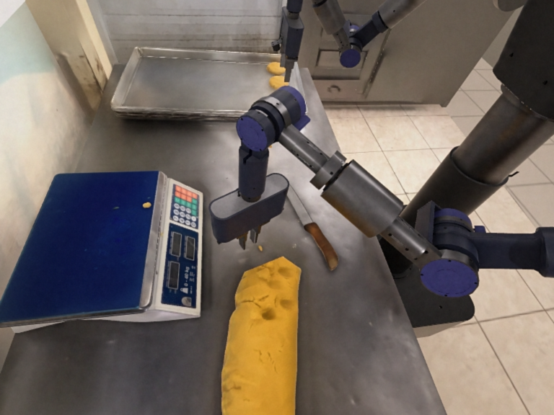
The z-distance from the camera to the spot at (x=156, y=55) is 110.1 centimetres.
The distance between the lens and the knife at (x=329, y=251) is 68.4 centimetres.
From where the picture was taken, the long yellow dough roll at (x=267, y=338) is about 51.1 centimetres away.
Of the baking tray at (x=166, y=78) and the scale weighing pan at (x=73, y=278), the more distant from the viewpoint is the baking tray.
